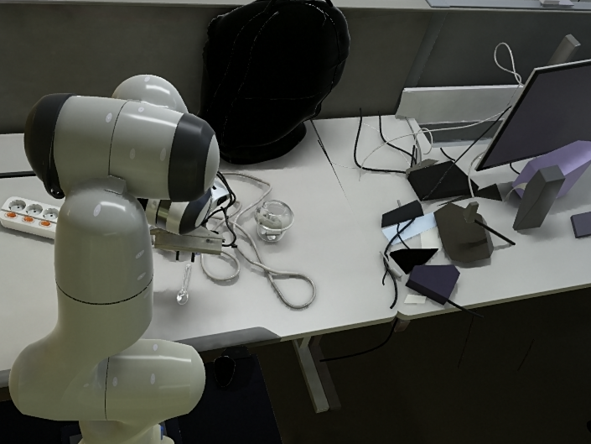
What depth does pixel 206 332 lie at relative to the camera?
51.26 inches

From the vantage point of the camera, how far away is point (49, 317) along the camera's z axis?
125.1cm

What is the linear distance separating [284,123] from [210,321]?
1.967ft

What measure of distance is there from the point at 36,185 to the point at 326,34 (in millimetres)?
850

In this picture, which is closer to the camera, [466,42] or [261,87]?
[261,87]

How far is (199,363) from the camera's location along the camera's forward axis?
0.782m

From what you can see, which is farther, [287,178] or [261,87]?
[287,178]

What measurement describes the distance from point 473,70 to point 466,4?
268mm

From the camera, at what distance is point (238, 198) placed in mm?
1594

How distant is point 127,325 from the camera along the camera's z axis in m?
0.660

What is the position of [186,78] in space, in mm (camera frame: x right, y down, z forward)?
(-309, -405, 1622)

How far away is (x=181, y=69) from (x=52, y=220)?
546 millimetres

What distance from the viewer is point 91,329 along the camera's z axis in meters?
0.647

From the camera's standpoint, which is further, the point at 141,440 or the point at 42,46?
the point at 42,46

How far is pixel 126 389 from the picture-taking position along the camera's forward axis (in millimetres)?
730

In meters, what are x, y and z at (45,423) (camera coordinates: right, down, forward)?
(-0.471, 0.379, 1.057)

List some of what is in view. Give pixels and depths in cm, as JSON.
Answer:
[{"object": "dark purple block", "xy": [437, 286], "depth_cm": 148.3}, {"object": "black backpack", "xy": [308, 45], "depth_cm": 146.6}, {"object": "dark olive-grey slab", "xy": [468, 237], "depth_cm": 163.0}]

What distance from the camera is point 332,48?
1533mm
